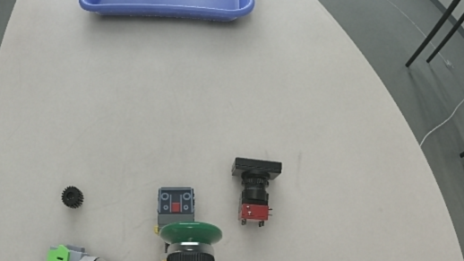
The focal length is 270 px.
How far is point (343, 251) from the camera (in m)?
0.24
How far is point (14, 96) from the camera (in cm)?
30.6
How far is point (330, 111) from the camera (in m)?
0.32
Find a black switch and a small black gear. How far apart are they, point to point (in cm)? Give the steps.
Black switch: at (256, 186), depth ≈ 24.4 cm
Small black gear: at (69, 194), depth ≈ 24.4 cm
Gap across the image ≈ 18.7 cm
Depth gap = 24.4 - 24.4 = 0.0 cm
Distance = sqrt(gap across the image^2 + depth gap^2) = sqrt(18.7^2 + 0.0^2) = 18.7 cm
